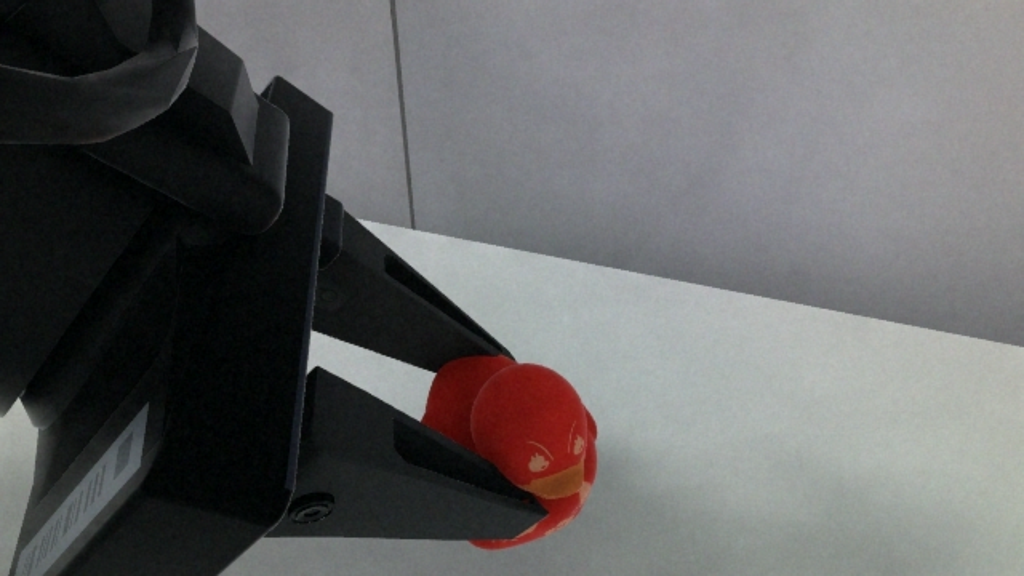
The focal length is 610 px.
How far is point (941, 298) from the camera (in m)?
0.31
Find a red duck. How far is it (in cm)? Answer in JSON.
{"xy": [498, 413], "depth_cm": 12.9}
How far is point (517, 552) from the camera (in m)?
0.21
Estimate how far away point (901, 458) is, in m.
0.24
